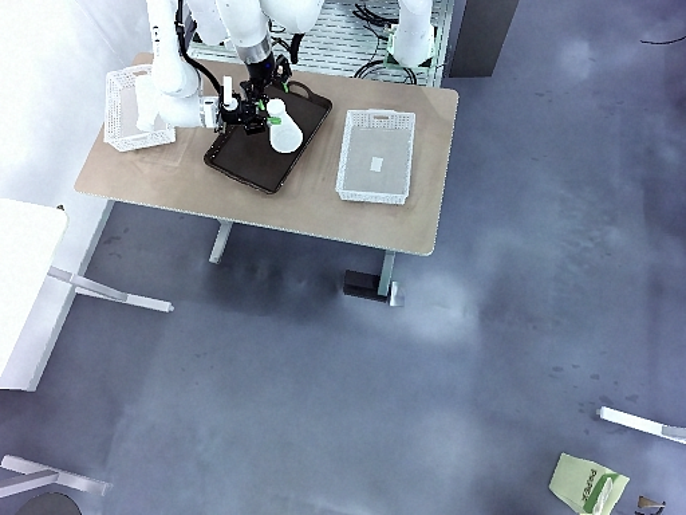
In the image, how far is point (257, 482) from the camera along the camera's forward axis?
181.6cm

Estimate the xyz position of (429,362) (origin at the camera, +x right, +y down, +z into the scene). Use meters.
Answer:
(0.419, 0.510, 1.923)

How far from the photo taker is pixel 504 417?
1.82 metres

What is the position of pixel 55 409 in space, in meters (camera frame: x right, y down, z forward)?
(-1.442, 0.763, 1.990)

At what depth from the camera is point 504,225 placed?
2.12m

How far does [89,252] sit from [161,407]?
3.163ft

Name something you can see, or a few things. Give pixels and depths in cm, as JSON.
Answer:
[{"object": "paper bag", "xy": [596, 484], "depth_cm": 141.8}, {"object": "white plastic basket", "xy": [366, 154], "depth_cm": 127.9}, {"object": "white plastic conical flask", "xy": [287, 133], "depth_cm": 122.6}]

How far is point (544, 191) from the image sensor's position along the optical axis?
2.16 meters

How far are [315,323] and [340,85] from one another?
114.7 cm

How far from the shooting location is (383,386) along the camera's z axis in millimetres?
1904

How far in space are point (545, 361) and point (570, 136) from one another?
1282mm

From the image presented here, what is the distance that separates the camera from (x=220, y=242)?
214.2 cm

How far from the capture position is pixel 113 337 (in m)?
2.09

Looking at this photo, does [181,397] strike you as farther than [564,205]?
No

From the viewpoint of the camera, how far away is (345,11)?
1.68m

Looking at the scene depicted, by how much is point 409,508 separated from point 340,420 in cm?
46.7

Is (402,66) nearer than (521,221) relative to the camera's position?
Yes

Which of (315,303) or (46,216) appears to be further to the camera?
(315,303)
